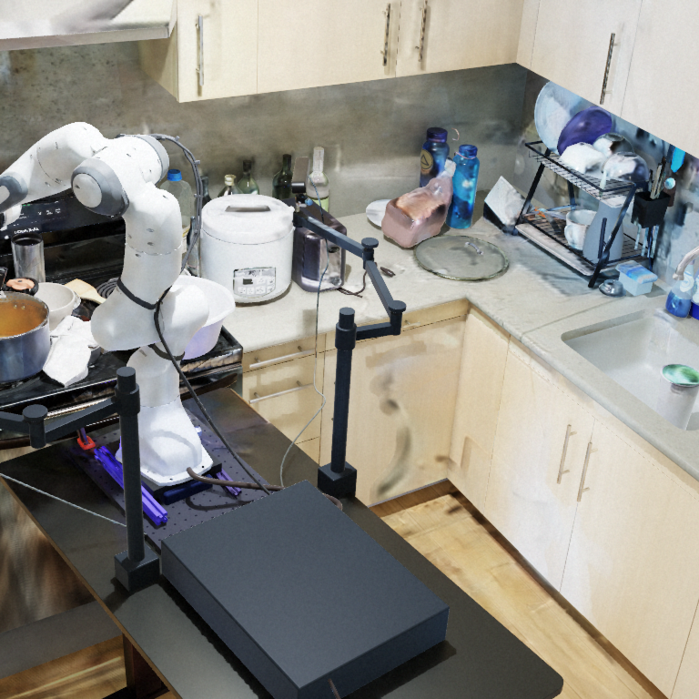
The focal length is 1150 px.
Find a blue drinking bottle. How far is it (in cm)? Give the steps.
Pixel: (470, 162)
Endpoints: (458, 229), (468, 144)
Span in pixels = √((468 - 458)² + (229 - 144)²) = 86 px
Real span ≈ 28.6 cm
Distance = focal length × real span / span in pixels = 1150 × 28.6 / 86 = 382.4 cm
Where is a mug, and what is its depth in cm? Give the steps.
Pixel: (580, 218)
Endpoints: (569, 245), (582, 209)
Span in pixels = √((582 - 569)² + (245 - 209)²) = 38 px
Real span ≈ 12.8 cm
Distance = focal length × real span / span in pixels = 1150 × 12.8 / 38 = 387.4 cm
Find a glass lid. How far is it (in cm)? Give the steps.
Pixel: (460, 259)
Endpoints: (414, 258), (507, 258)
Span in pixels = 507 - 414 = 93 px
Real span ≈ 30.4 cm
Distance = focal length × real span / span in pixels = 1150 × 30.4 / 93 = 375.9 cm
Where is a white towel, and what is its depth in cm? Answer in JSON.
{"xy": [69, 342], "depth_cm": 286.5}
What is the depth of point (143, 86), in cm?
325.4
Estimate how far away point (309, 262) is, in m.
3.365
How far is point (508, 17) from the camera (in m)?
3.511
